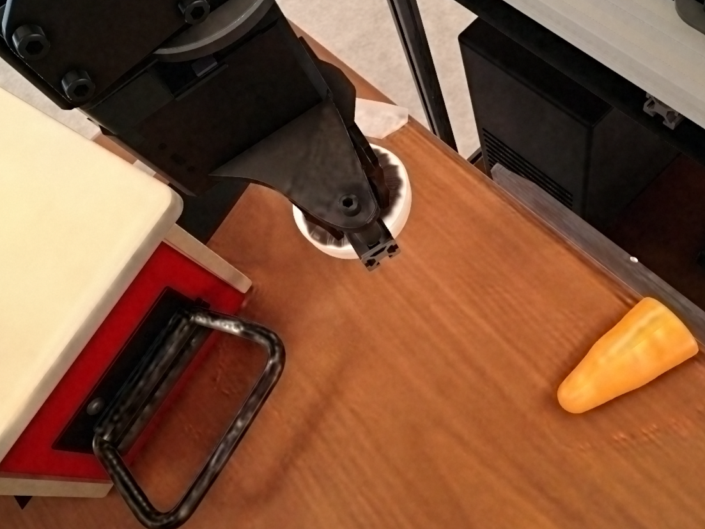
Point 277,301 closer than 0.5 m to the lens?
yes
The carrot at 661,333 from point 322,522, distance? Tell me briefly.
Estimated: 0.173 m.
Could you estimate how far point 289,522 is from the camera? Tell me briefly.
It's 0.308 m away.
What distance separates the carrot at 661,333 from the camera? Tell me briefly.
About 0.261 m from the camera.
